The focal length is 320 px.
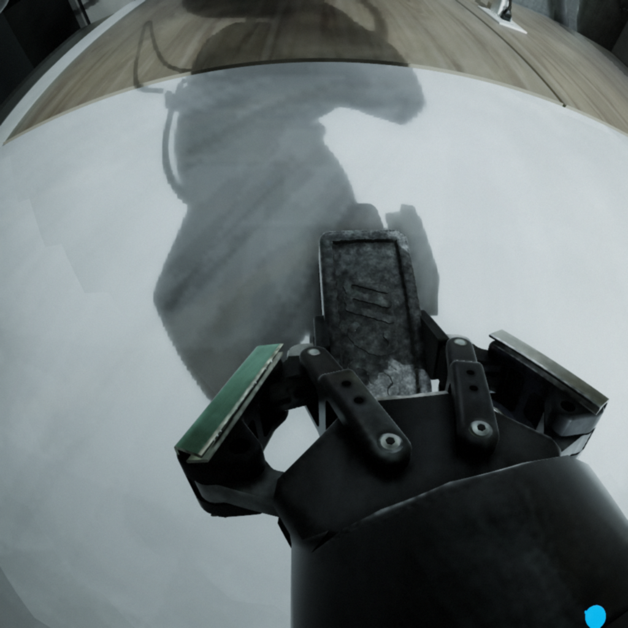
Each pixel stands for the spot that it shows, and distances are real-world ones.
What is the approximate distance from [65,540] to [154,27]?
816 millimetres

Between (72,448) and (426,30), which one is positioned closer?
(72,448)

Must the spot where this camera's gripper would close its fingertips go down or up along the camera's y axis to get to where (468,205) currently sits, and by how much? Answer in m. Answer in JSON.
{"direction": "up", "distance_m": 0.091}

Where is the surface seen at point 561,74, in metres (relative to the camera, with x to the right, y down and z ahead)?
(0.468, -0.453, 0.339)

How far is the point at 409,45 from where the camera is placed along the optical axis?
0.32 m

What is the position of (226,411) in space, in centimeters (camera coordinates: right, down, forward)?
(-2.5, 2.8, 8.6)

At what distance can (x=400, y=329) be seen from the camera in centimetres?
15.5

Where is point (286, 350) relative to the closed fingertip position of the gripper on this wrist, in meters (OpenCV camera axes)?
(-0.046, 0.014, 0.008)

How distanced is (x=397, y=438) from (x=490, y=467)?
27 millimetres

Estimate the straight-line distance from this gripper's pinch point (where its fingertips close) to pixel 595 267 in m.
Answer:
0.22

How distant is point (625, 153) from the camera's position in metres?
0.27

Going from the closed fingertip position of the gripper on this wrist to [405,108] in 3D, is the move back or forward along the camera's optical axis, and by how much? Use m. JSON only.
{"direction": "forward", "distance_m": 0.084}

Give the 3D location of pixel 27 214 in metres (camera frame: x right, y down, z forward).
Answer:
(-0.310, -0.107, 0.229)

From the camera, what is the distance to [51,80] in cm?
37.1

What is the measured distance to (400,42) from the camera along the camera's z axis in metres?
0.32

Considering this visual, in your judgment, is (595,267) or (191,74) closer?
(595,267)

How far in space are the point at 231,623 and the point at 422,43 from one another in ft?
2.16

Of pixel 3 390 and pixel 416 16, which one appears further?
pixel 416 16

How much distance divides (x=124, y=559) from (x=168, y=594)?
3.6 centimetres

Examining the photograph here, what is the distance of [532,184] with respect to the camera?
22.5 cm

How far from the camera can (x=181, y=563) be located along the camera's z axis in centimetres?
13.6

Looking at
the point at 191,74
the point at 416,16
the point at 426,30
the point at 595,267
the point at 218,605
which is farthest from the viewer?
the point at 416,16

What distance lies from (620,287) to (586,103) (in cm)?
39.9

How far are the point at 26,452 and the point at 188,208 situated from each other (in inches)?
9.17

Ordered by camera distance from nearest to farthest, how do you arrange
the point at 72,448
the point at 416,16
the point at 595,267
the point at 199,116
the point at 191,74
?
1. the point at 72,448
2. the point at 595,267
3. the point at 199,116
4. the point at 191,74
5. the point at 416,16

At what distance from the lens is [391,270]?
0.17 metres

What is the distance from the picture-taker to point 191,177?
0.23m
